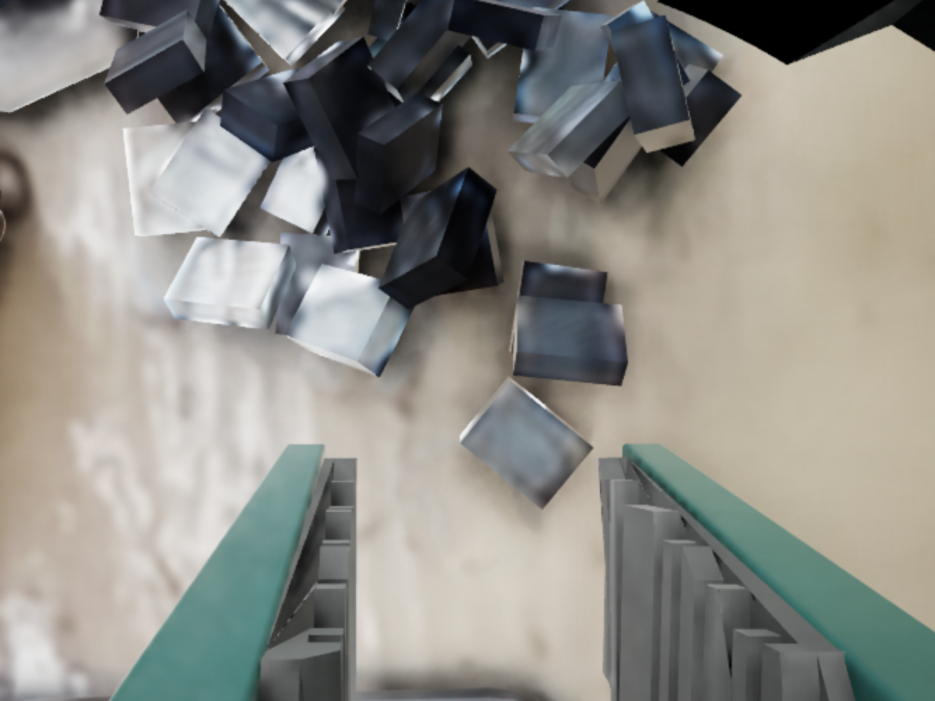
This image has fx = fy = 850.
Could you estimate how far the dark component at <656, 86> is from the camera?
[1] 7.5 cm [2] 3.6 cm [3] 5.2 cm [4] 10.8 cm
[1]
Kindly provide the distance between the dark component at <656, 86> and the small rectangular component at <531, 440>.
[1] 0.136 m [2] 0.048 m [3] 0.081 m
[2]
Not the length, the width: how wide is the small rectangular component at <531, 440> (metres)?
0.013 m
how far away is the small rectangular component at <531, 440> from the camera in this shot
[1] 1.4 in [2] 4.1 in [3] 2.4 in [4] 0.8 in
[2]
